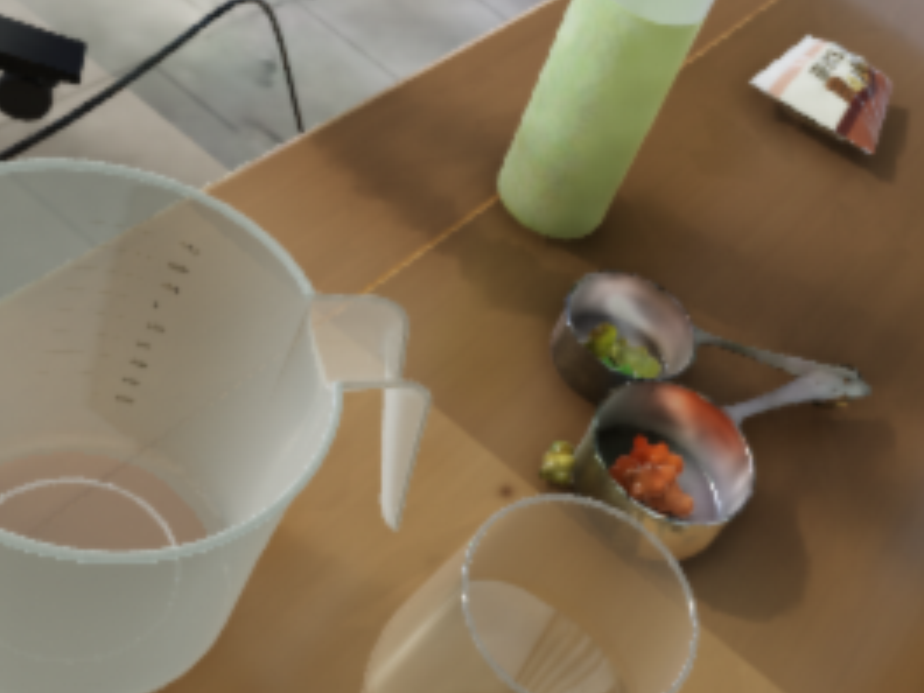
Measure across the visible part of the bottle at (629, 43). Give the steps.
True size: about 5.3 cm
Edge pixels: (567, 13), (678, 68)
Apparent size = sqrt((678 - 567)^2 + (68 - 13)^2) = 124 px
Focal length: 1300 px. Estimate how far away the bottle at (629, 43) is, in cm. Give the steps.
Depth = focal length * true size / apparent size = 1300 * 5.3 / 124 = 55.6 cm
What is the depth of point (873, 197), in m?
0.75
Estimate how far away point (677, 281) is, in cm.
63.8
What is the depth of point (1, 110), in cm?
171.3
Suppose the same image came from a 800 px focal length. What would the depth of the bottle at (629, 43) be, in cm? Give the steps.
Depth = focal length * true size / apparent size = 800 * 5.3 / 124 = 34.2 cm
